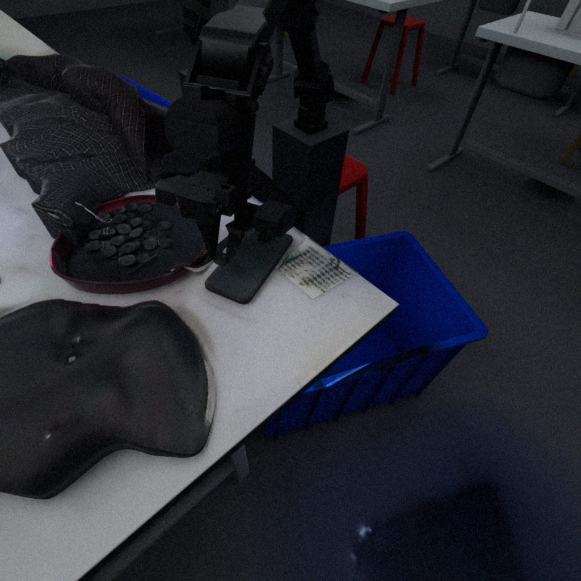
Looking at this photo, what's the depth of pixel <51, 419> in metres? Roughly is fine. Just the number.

0.35

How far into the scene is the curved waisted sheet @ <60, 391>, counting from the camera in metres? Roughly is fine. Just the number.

0.38

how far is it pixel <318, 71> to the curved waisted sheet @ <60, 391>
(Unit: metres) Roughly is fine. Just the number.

0.74

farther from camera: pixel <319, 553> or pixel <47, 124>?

pixel <319, 553>

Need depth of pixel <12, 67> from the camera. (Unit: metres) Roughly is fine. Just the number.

0.84

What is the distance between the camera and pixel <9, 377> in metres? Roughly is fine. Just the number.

0.40

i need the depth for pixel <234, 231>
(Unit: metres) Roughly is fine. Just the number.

0.46

